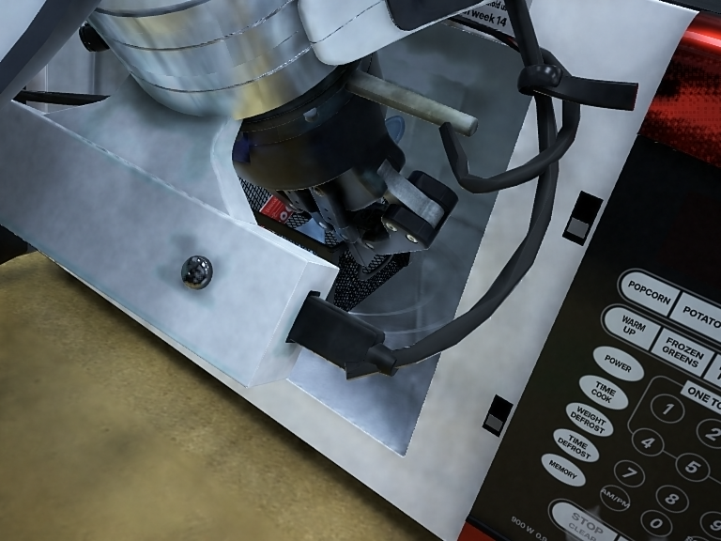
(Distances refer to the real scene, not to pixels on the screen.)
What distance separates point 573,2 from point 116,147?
164 mm

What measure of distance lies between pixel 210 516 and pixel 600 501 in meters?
0.20

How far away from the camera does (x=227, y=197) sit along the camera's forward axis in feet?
0.64

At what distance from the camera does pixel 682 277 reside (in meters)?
0.21

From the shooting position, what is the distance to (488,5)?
0.838 feet

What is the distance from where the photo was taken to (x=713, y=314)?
212mm

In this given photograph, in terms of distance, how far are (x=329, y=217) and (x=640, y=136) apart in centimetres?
14.7

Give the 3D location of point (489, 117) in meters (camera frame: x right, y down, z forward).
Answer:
(0.115, -0.136, 0.599)

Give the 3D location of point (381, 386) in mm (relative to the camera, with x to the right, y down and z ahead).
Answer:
(12, 68, 394)

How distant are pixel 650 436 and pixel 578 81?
0.13 metres

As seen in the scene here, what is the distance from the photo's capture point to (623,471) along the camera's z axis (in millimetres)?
245

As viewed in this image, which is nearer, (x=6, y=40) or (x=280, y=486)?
(x=6, y=40)

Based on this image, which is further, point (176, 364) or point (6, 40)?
point (176, 364)

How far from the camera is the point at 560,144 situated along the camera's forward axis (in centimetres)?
18.6

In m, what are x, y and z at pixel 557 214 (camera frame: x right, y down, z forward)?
(0.077, -0.022, 0.264)

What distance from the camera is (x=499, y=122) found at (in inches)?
23.44

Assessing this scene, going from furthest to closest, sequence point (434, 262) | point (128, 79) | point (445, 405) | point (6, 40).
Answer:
1. point (434, 262)
2. point (445, 405)
3. point (128, 79)
4. point (6, 40)

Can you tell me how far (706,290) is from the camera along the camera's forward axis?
0.692 feet

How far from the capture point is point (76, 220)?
209 mm

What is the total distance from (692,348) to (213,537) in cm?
24.6

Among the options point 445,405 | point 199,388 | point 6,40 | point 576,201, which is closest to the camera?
point 6,40

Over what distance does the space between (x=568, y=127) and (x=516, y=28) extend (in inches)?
1.47

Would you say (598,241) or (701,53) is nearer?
(701,53)
